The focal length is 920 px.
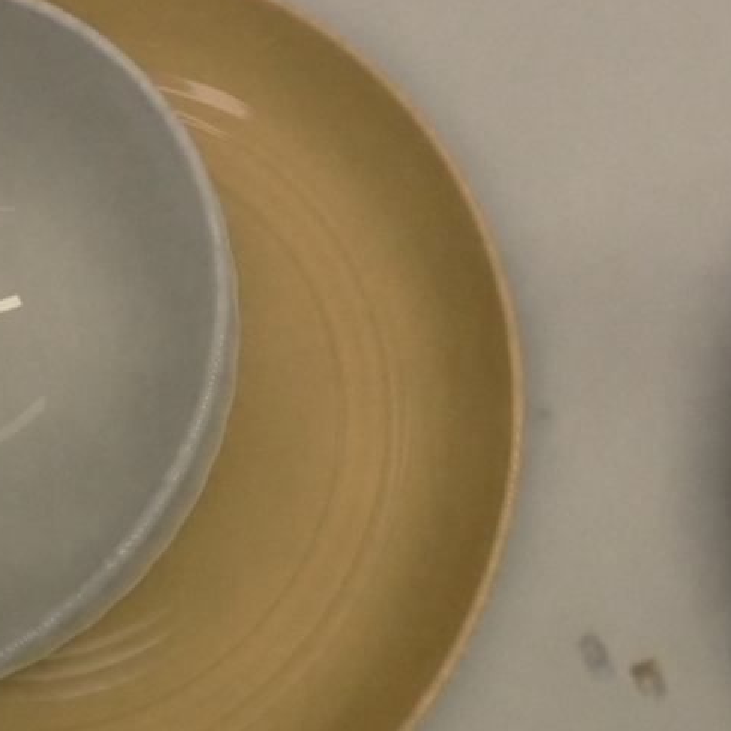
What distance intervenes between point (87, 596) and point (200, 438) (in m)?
0.026

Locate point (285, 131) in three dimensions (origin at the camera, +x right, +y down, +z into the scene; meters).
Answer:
(-0.018, -0.052, 0.208)

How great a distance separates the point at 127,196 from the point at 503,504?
0.091 m

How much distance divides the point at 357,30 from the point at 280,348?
0.083 m

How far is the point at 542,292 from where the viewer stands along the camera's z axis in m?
0.209

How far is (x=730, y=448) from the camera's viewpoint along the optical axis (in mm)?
200

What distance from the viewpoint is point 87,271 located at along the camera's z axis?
0.186 m

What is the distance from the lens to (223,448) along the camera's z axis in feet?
0.633

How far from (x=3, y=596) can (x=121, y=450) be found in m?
0.035

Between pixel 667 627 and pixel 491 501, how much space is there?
0.166 ft

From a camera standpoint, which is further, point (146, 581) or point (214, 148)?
point (214, 148)

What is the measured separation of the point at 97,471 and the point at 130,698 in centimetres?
4.6

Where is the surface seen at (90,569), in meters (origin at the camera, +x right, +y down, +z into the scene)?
(-0.049, 0.036, 0.159)

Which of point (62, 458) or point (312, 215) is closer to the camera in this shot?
point (62, 458)

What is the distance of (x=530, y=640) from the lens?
7.37 inches

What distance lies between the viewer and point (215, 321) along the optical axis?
13.1 centimetres

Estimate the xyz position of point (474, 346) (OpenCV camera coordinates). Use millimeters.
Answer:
(21, -4, 184)

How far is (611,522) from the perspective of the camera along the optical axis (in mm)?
195

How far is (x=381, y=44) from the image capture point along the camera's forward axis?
226 mm

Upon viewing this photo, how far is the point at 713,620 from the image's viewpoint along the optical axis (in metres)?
0.189
